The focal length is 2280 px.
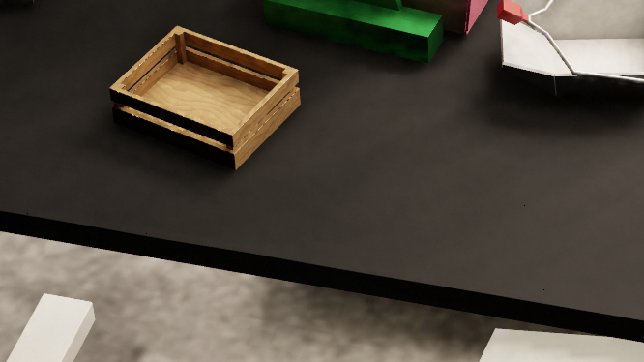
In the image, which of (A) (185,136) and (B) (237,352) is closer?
(A) (185,136)

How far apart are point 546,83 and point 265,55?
22.8cm

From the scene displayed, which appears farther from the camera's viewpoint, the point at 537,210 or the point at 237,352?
the point at 237,352

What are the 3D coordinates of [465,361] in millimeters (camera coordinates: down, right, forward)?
(205, 163, 2590)

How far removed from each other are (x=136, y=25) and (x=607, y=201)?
422 mm

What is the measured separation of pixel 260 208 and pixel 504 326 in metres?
1.025

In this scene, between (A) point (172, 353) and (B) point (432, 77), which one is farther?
(A) point (172, 353)

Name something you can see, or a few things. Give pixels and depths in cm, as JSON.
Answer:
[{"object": "scoop", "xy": [573, 64], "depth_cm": 174.9}, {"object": "crate", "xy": [169, 103], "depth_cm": 173.3}]

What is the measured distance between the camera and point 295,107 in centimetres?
172.7

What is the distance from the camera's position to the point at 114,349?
8.635ft

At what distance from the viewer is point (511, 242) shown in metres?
1.608

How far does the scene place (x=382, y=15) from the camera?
1769 millimetres

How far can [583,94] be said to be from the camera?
1.718 meters

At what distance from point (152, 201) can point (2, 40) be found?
23.9cm

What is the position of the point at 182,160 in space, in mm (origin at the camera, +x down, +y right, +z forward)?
(-15, -104, 1692)

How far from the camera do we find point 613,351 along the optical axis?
2578mm

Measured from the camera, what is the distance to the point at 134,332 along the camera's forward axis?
265.2 cm

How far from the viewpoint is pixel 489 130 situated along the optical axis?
1.701 meters
